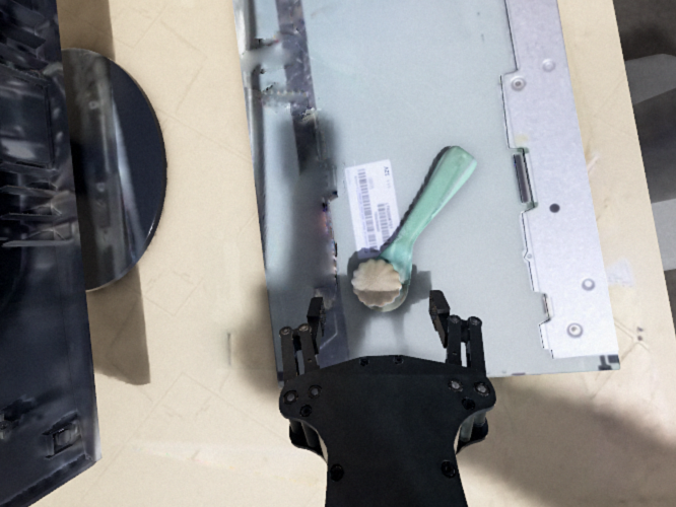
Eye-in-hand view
Operator: How far into the scene is pixel (155, 86), counting from the camera?
Options: 5.7 cm | 12.3 cm | 26.3 cm
Robot: 26.3 cm
Operator: Which is more close to camera, pixel (458, 343) or the green handled brush located at (387, 283)?
Options: the green handled brush located at (387, 283) | pixel (458, 343)
Robot: pixel (458, 343)
Operator: For this image, is pixel (490, 198) less than 42 cm away from the camera?
Options: No | Yes
Robot: Yes
Operator: Report the point-to-point distance between pixel (155, 86) and the green handled brush located at (387, 283).
Options: 29.5 cm | 51.4 cm | 155.5 cm | 89.4 cm
Robot: 29.5 cm
Operator: Which is farther away in this picture, pixel (228, 188) or pixel (508, 76)?
Options: pixel (508, 76) | pixel (228, 188)
Robot: pixel (228, 188)
